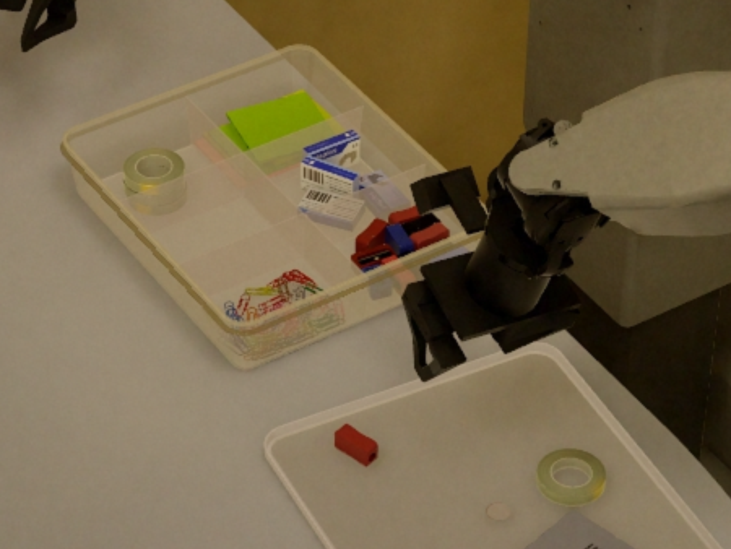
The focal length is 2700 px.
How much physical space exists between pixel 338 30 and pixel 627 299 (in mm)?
689

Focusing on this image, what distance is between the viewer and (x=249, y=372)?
2121 mm

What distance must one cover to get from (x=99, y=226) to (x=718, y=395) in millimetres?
716

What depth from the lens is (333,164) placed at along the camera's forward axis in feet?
7.449

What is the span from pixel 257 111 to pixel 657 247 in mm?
373

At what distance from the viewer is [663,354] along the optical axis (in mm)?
2524

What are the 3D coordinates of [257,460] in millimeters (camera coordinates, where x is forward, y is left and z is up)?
(2048, 82, -141)

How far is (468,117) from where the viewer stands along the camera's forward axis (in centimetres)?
318.0

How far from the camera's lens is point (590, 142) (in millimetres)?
1796

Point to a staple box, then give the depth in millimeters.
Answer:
(325,179), 2270 millimeters

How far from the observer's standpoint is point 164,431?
6.793 feet

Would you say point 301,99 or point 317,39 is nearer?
point 301,99

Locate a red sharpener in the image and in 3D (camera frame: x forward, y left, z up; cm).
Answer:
(354, 447), at (203.4, 0.8, -13.0)

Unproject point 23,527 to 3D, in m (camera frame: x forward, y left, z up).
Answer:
(1.992, 0.253, -0.187)

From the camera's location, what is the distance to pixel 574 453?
6.686ft

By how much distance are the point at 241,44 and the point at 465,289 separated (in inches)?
23.36

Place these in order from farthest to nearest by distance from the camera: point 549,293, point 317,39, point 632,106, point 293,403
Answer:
point 317,39 → point 293,403 → point 549,293 → point 632,106

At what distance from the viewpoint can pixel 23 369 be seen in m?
2.122

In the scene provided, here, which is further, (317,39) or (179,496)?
(317,39)
